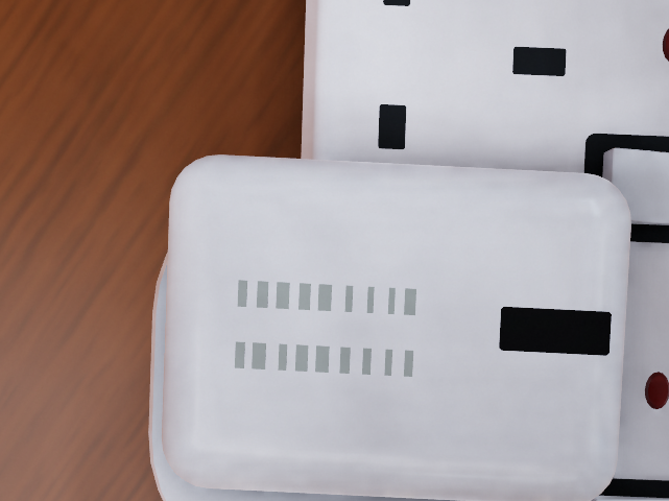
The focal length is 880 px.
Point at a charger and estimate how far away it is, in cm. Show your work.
Pixel: (330, 457)
Edge pixels: (150, 366), (622, 389)
Span in the image = √((622 - 150)² + (389 - 366)²) = 473 px
Real span ≈ 5.6 cm
Distance = focal length × real span / span in the image = 880 × 5.6 / 473 = 10.4 cm
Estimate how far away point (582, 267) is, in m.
0.100
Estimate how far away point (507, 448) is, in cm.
10.1
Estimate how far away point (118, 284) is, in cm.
16.7
